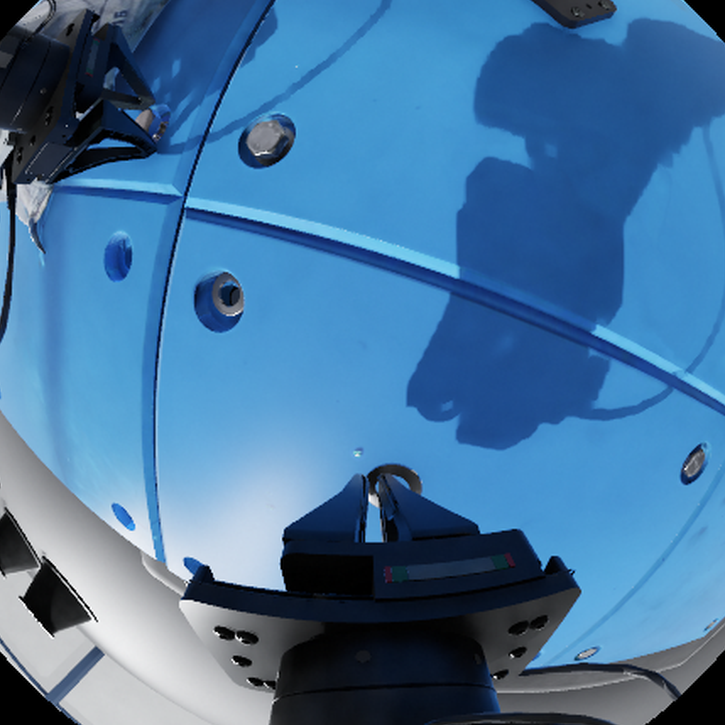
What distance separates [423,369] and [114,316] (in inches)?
9.55

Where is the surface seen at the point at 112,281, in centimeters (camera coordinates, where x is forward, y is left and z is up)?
(20.4, 20.3, 6.3)

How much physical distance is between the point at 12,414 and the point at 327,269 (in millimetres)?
592

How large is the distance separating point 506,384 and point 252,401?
0.514 feet

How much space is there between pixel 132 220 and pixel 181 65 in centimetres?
13.6

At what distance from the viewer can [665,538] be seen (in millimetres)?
178

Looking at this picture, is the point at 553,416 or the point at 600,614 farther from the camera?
the point at 600,614

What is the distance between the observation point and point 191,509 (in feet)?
0.803

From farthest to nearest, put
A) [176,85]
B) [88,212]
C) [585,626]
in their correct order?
[585,626], [88,212], [176,85]

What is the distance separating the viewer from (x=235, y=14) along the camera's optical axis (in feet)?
0.439

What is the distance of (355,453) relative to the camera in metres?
0.200

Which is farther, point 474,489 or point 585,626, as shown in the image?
point 585,626

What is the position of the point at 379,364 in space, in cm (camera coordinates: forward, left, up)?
(18.3, -1.0, -0.1)

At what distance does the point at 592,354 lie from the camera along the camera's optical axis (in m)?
0.160

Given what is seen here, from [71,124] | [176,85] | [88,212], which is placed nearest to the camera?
[71,124]

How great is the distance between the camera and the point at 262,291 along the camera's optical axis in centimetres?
18.5

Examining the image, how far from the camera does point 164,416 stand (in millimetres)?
223

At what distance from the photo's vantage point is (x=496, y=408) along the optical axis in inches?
7.01

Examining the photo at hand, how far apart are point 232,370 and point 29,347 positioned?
334 millimetres

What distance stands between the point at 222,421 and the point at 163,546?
0.761 ft

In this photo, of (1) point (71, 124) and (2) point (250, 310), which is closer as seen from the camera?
(1) point (71, 124)

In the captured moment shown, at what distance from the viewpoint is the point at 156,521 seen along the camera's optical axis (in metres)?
0.272

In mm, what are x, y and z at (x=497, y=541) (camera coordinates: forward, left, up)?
(76, -37, -50)
